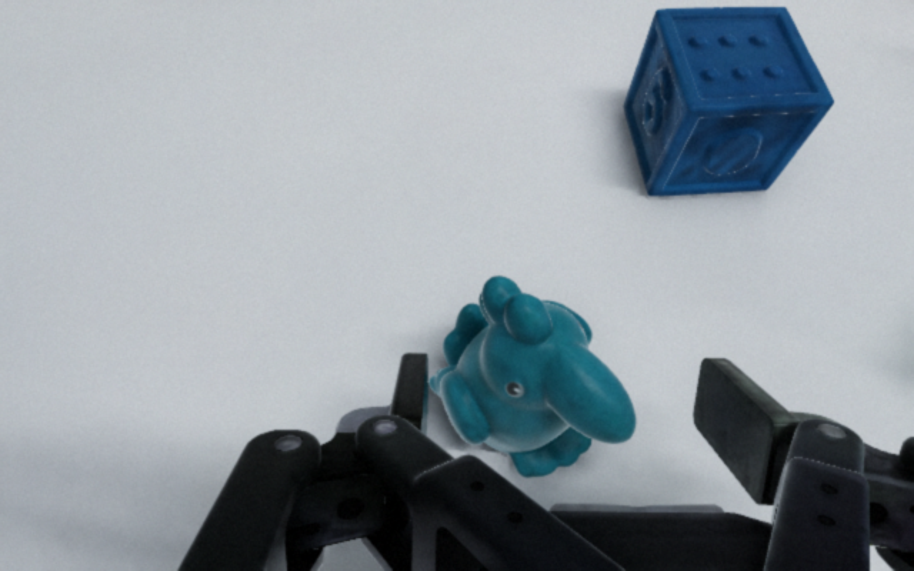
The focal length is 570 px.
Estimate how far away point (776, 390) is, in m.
0.21
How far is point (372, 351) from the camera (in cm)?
22.0
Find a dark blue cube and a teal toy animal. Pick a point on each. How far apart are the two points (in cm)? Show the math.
Dark blue cube: at (759, 74), depth ≈ 21.6 cm
Teal toy animal: at (511, 370), depth ≈ 15.5 cm
Gap across the image ≈ 14.3 cm
Depth gap = 21.6 - 15.5 = 6.1 cm
Total distance = sqrt(gap across the image^2 + depth gap^2) = sqrt(14.3^2 + 6.1^2) = 15.5 cm
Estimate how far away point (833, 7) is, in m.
0.31
